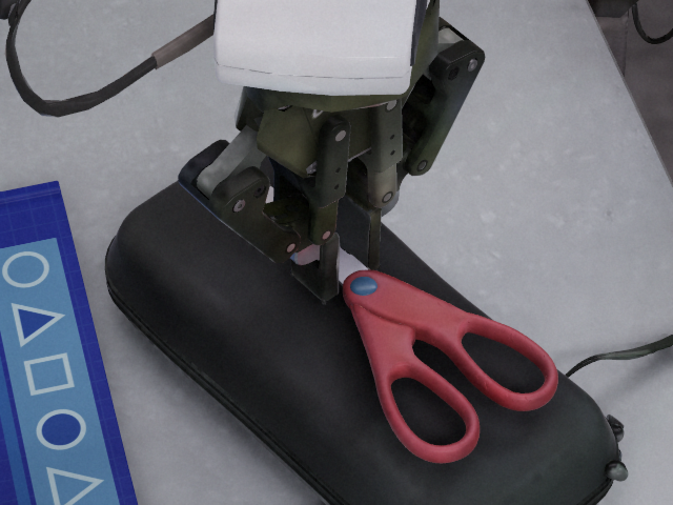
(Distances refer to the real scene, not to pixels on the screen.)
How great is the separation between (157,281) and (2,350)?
71mm

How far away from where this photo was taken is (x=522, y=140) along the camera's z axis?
101.6 cm

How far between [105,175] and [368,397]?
0.218 metres

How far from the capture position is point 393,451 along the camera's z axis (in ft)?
2.727

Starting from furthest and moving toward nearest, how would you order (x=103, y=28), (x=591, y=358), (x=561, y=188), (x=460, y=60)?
(x=103, y=28)
(x=561, y=188)
(x=591, y=358)
(x=460, y=60)

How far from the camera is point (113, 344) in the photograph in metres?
0.936

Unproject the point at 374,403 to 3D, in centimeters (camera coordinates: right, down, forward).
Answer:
(1.5, 6.0, 84.5)

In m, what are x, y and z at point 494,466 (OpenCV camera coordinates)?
(0.062, 0.083, 0.827)

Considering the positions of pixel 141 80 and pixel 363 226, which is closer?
pixel 363 226

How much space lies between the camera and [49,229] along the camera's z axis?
3.065 ft

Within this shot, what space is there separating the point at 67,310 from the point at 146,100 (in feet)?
0.535

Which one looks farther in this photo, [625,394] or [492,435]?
[625,394]

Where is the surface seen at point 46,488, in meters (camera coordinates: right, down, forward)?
(-0.115, 0.094, 0.847)

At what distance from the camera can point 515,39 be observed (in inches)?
41.78

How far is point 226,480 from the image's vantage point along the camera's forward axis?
35.01 inches

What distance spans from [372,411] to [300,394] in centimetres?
3.0

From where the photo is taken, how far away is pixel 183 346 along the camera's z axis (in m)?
0.887

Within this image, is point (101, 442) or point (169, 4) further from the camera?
point (169, 4)

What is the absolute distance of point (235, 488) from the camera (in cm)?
88.7

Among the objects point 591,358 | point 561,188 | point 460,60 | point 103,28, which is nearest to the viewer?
point 460,60

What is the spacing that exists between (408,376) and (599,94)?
0.256 m

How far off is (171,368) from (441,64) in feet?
0.653

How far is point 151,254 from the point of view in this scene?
2.947 feet
